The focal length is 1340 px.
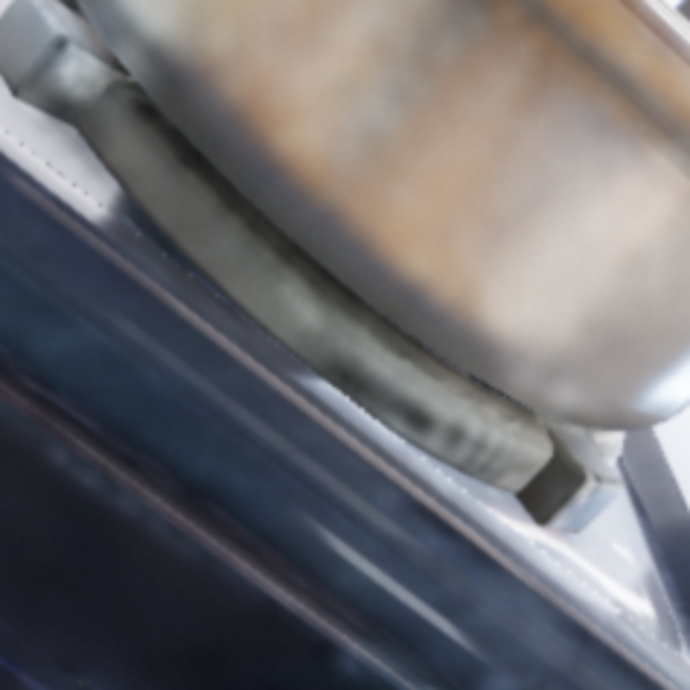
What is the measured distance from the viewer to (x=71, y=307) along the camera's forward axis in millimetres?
91

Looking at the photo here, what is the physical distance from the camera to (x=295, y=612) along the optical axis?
92 mm

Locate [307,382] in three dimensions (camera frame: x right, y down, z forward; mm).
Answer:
(-3, 3, 101)

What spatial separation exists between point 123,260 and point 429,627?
3.5cm

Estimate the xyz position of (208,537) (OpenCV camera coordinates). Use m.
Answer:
(-0.009, 0.013, 0.091)

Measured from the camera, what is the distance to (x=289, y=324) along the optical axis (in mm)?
114

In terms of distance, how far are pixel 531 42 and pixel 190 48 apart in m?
0.03

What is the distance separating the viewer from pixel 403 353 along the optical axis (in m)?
0.12

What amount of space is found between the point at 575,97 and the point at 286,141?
22 mm

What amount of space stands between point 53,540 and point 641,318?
0.05m

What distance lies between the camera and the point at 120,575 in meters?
0.09

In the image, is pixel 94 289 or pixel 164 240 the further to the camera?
pixel 164 240

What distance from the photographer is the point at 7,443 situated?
8.7 centimetres

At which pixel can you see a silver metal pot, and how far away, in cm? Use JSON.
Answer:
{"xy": [467, 24], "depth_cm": 10.1}

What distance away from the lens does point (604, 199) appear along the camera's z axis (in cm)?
10.7

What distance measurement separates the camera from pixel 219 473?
0.09m
